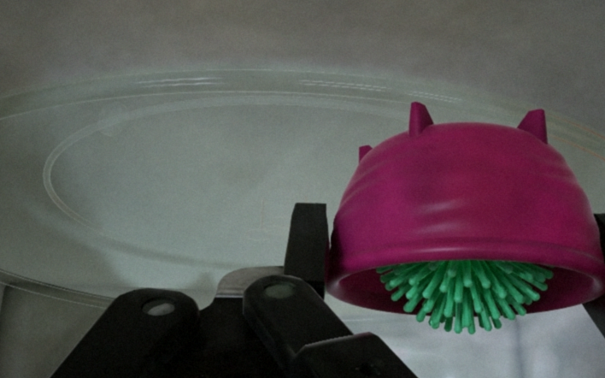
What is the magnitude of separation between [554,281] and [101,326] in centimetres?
10.6

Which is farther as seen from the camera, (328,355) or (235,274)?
(235,274)

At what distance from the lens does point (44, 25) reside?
0.252 m

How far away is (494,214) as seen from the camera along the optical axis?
135mm

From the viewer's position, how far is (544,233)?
0.136 m

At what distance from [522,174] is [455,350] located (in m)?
0.482

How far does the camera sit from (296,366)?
0.103 metres

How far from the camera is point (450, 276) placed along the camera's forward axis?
5.70 inches

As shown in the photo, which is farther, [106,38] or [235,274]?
[106,38]

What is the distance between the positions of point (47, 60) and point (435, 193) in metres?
0.183

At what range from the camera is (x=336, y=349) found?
0.100 metres

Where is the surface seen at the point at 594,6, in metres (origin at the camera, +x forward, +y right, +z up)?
(0.233, 0.091, 0.057)

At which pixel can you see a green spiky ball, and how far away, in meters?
[433,280], 0.152 meters

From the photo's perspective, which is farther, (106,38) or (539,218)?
(106,38)

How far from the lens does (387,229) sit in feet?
0.463

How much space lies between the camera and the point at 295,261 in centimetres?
13.9

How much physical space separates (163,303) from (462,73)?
18.4 cm

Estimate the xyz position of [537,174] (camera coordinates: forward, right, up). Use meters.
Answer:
(0.141, 0.044, 0.003)
